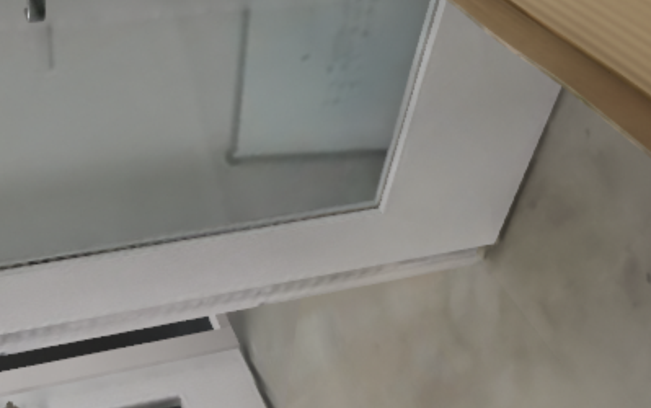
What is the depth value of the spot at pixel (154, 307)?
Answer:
2.03 metres
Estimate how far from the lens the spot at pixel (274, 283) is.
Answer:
2.04 metres
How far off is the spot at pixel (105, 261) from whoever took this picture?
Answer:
1.80 metres
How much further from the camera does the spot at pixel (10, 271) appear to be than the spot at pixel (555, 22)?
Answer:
1.40 metres
